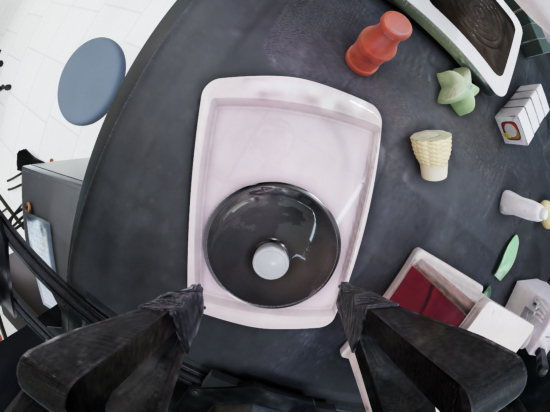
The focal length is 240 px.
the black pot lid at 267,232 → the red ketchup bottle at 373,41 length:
16.3 centimetres
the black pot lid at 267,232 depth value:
19.1 centimetres
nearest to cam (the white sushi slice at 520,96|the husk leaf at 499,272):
The white sushi slice
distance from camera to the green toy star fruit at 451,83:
16.2 centimetres
